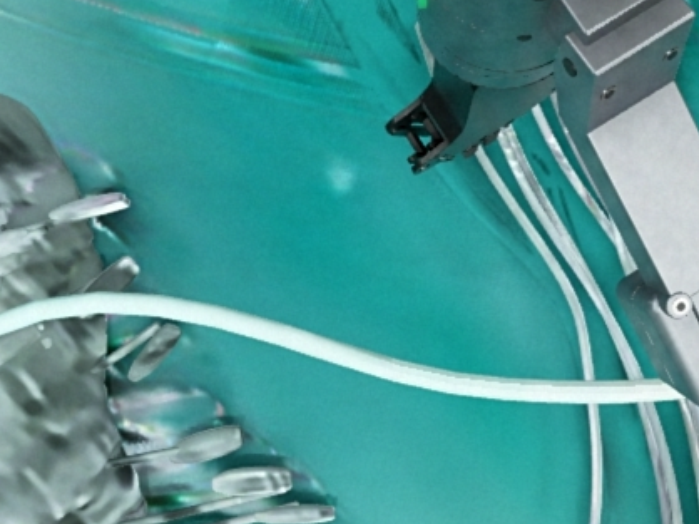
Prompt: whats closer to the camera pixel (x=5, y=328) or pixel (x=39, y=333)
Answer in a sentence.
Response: I'd say pixel (x=5, y=328).

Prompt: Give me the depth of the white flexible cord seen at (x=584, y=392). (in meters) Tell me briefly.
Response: About 0.313 meters.

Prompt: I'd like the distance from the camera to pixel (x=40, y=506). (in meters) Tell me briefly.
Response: Somewhere near 0.415 meters.

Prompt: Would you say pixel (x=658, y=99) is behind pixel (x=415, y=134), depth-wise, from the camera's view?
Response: No.

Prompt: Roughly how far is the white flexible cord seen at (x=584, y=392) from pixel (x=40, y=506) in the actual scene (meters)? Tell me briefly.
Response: 0.287 meters

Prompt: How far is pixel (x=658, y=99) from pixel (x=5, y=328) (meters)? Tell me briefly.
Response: Estimated: 0.269 meters.

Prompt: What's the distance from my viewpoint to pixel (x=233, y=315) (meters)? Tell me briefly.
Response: Somewhere near 0.321 meters.

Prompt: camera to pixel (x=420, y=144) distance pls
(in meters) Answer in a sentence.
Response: That's 0.345 meters.

